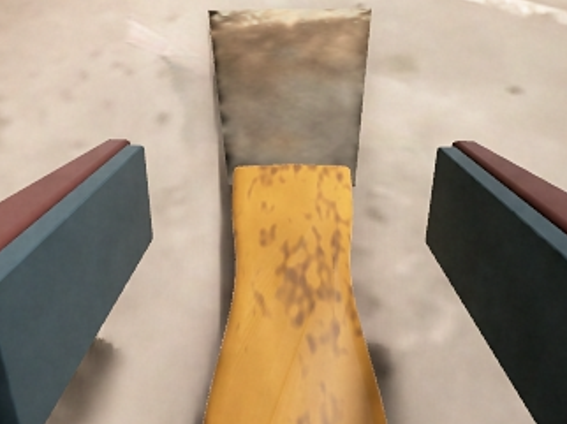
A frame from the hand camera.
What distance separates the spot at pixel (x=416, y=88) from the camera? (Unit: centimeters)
It's 18.4 cm away.
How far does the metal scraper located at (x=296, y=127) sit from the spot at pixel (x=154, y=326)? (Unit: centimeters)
The distance is about 7.3 cm.
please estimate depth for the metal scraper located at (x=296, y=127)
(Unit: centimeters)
About 16.5 cm from the camera.
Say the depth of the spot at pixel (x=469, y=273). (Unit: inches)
Depth: 3.3 in.
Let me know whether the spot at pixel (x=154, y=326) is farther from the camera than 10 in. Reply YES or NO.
NO
